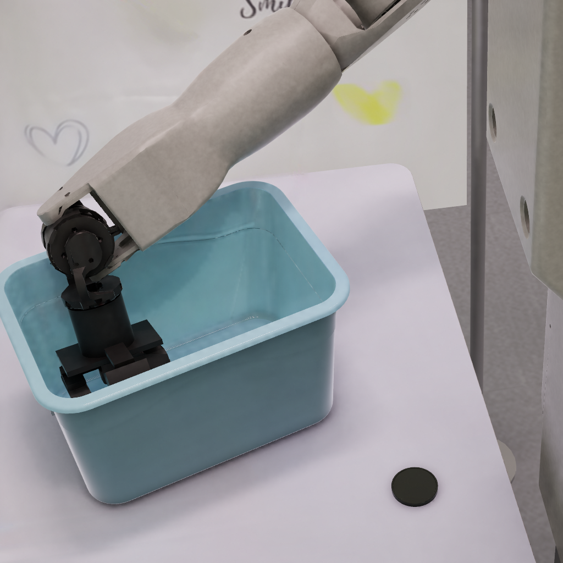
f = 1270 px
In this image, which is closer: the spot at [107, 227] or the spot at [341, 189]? the spot at [107, 227]
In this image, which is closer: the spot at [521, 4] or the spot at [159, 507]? the spot at [521, 4]
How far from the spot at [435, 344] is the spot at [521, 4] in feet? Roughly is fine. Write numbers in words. two feet
